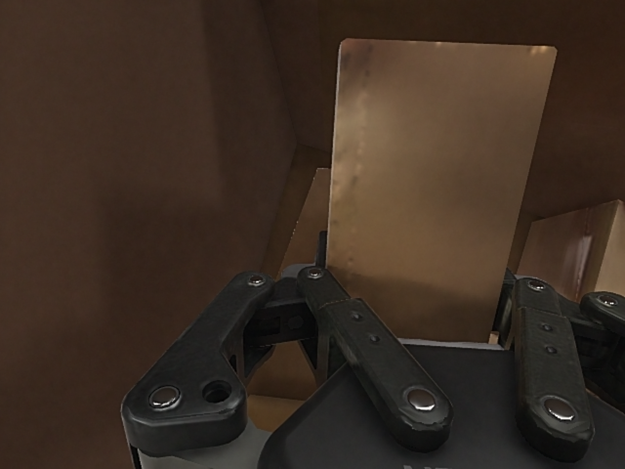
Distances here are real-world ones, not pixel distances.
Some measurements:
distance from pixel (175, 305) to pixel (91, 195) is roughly 6.4 inches
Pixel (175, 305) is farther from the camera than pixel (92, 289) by 4.7 inches.
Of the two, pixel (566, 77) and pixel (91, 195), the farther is pixel (566, 77).
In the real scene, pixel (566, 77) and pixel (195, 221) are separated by 12.7 inches, point to point.
